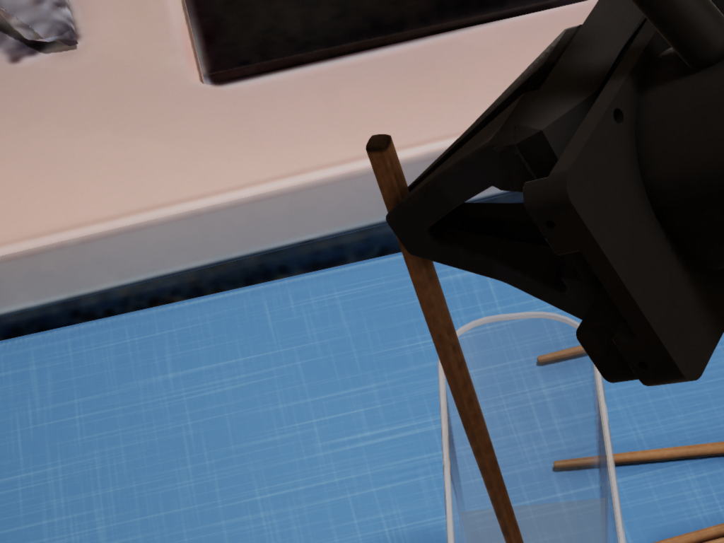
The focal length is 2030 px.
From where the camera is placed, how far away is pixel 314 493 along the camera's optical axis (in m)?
0.88

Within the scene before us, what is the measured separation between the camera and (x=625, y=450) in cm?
87.9

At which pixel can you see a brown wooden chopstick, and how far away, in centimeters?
(462, 379), 60.7 centimeters

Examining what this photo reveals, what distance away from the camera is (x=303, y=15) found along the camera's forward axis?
1.07 meters

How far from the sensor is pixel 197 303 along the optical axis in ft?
3.25

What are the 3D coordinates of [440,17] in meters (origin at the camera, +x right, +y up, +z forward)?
(0.040, 0.131, 1.050)

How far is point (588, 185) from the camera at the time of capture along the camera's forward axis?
1.542 ft

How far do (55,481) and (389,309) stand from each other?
0.18 m

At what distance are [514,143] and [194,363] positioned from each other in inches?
18.87

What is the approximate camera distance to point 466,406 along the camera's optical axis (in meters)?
0.61

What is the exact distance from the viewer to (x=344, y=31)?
1051mm

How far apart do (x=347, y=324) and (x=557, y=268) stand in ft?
1.41

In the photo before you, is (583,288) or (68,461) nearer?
(583,288)

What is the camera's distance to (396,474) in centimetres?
88.5

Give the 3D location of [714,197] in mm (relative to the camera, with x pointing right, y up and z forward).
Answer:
(82, 17, 475)

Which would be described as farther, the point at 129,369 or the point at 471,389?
the point at 129,369

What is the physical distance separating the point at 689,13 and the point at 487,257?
0.10 metres

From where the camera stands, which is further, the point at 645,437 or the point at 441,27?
the point at 441,27
